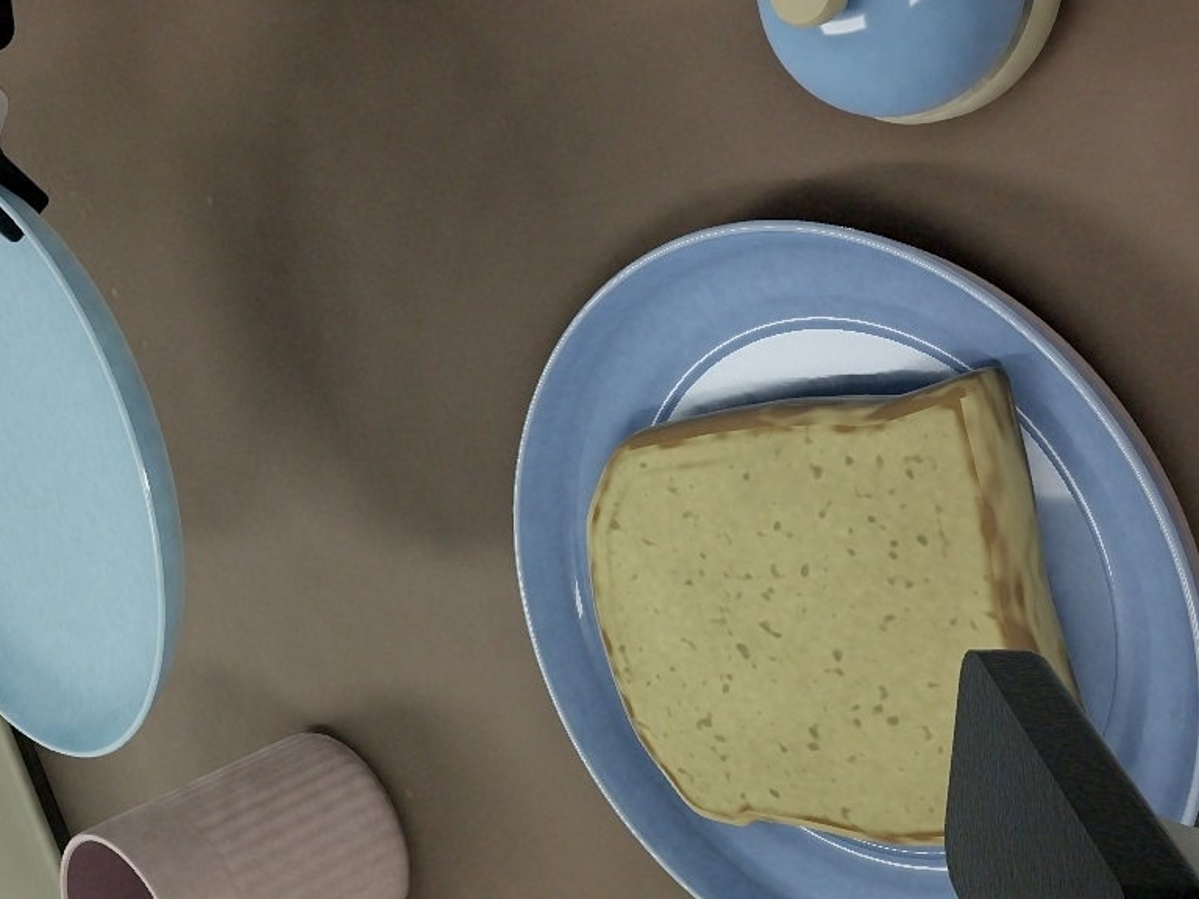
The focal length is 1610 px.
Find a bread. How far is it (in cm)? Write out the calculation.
Pixel: (773, 523)
Edge pixels: (780, 399), (881, 842)
Size in pixels = √((881 − 780)² + (842 − 399)²) = 454 px
Actual size ≈ 11.2 cm
Distance = focal length × actual size / size in pixels = 1610 × 11.2 / 454 = 39.7 cm
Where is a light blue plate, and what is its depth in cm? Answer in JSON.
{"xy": [19, 387], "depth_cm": 47.9}
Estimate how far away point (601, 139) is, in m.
0.438
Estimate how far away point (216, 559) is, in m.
0.632
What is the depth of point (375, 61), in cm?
49.4
